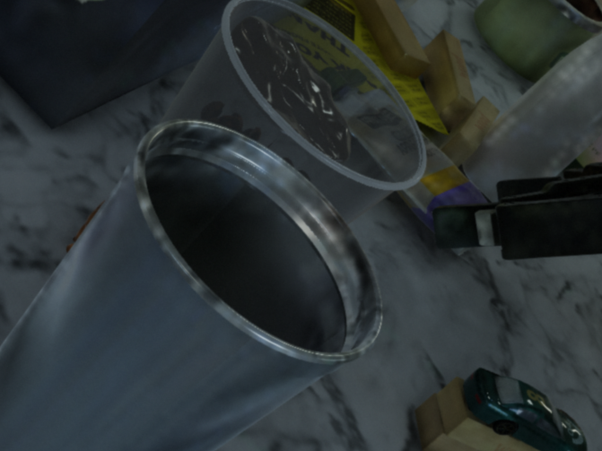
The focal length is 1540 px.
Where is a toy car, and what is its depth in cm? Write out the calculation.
Pixel: (531, 411)
Edges: (516, 438), (540, 391)
Size in the image = sqrt((540 - 516)**2 + (438 - 391)**2) = 53 px
Actual size ~ 2.4 cm
Distance from the camera = focal length * actual size / size in the image = 1540 * 2.4 / 53 = 69.7 cm
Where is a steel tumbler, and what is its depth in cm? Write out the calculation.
Pixel: (197, 302)
Edges: (83, 230), (224, 443)
Size in the image = sqrt((224 - 83)**2 + (443 - 230)**2) = 255 px
Actual size ~ 7.9 cm
Distance from the camera = focal length * actual size / size in the image = 1540 * 7.9 / 255 = 47.7 cm
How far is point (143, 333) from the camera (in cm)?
44.8
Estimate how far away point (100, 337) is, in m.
0.46
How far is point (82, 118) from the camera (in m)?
0.69
